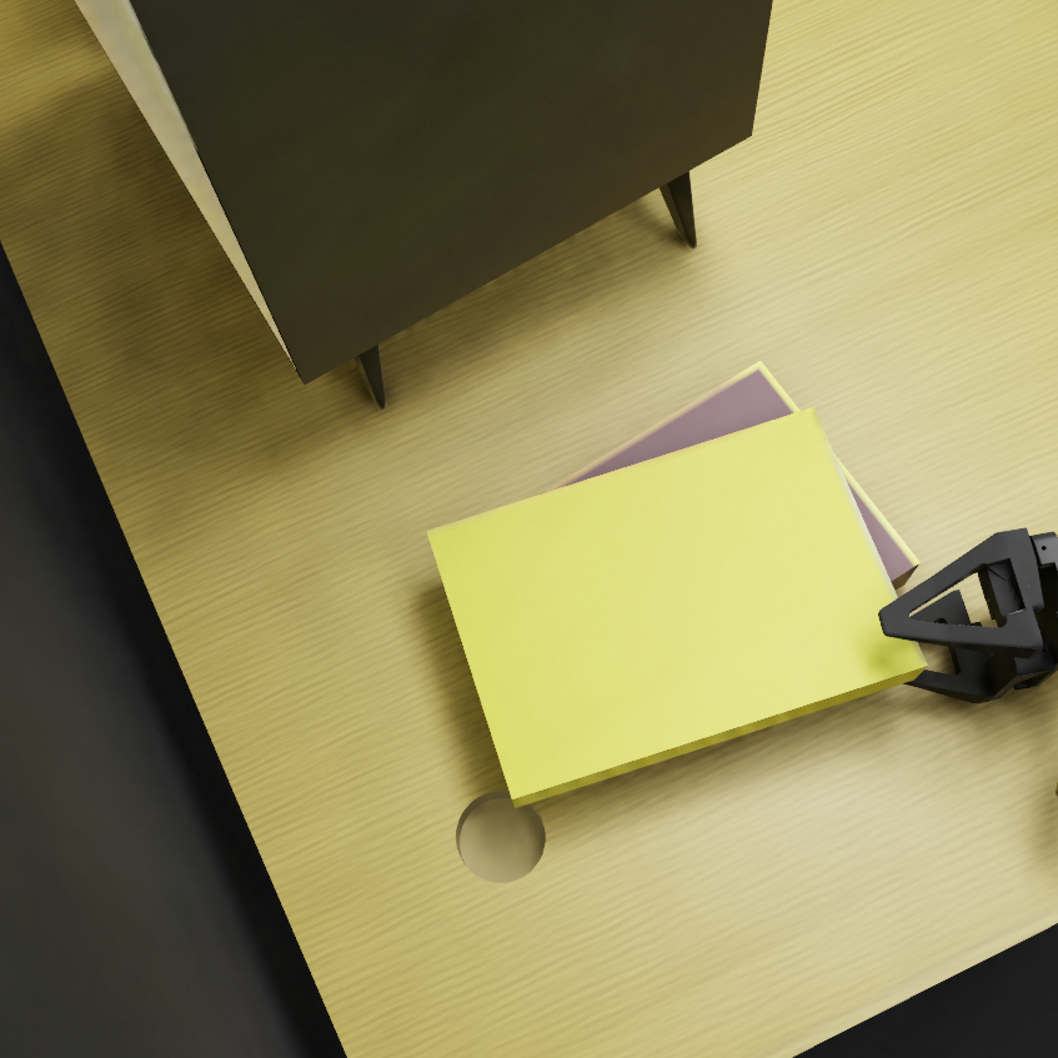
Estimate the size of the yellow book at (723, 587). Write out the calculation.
Actual size ≈ 24.7 cm
Edge pixels: (471, 669), (872, 540)
Apparent size = sqrt((872 - 471)^2 + (669 - 540)^2) = 421 px
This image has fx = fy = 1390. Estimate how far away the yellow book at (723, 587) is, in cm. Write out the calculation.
Depth = focal length * actual size / apparent size = 1390 * 24.7 / 421 = 81.6 cm
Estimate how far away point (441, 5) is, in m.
0.623
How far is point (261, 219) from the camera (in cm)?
68.4
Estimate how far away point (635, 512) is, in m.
0.836
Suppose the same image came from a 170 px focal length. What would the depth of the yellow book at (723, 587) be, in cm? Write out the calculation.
Depth = focal length * actual size / apparent size = 170 * 24.7 / 421 = 10.0 cm
